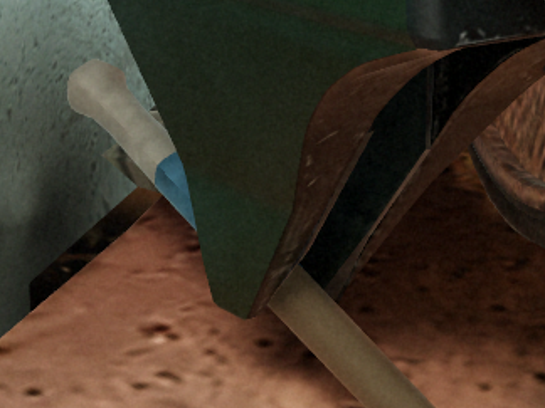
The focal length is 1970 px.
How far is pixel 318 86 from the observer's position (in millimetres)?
290

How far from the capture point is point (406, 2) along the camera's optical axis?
257 mm

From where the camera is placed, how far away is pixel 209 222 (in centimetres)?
35.6

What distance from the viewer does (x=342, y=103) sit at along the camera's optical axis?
0.297m

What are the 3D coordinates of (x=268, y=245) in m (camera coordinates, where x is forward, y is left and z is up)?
(0.339, 0.001, -0.007)

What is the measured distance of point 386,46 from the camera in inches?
10.48

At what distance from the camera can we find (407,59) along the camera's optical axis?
282mm

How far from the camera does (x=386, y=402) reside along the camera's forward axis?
1.090ft

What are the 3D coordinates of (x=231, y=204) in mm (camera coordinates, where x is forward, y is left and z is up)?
(346, 7, 0)

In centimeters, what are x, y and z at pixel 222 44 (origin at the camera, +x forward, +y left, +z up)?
(31.1, 0.8, 2.5)

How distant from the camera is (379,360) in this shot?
339mm

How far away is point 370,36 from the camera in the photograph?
0.268 m
